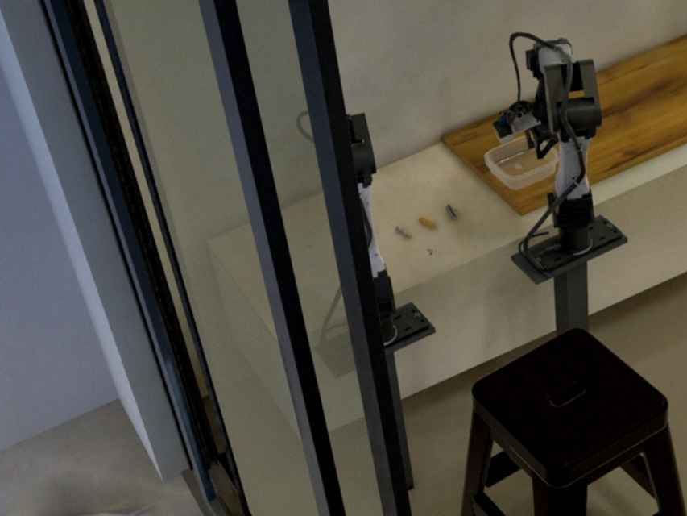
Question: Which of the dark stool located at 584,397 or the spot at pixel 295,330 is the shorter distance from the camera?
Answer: the spot at pixel 295,330

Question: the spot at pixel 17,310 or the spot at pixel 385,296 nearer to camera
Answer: the spot at pixel 385,296

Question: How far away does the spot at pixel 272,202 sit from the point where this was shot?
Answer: approx. 4.3 feet

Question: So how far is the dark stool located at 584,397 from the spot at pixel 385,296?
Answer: approx. 1.4 feet

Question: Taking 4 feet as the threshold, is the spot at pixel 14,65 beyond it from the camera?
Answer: yes

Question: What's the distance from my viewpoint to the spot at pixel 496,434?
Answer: approx. 8.1 feet

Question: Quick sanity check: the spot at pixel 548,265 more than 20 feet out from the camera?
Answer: no

